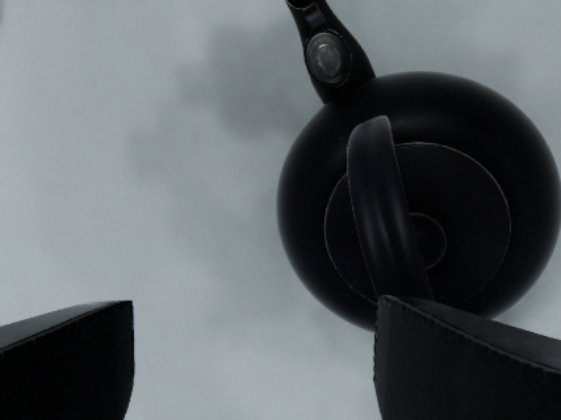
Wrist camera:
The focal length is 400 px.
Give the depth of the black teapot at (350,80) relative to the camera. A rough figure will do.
18 cm
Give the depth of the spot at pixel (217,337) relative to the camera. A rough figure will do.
31 cm
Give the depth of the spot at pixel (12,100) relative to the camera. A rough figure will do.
30 cm
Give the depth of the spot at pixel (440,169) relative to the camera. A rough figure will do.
16 cm
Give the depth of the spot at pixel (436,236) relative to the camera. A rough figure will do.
15 cm
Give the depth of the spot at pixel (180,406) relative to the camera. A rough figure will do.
33 cm
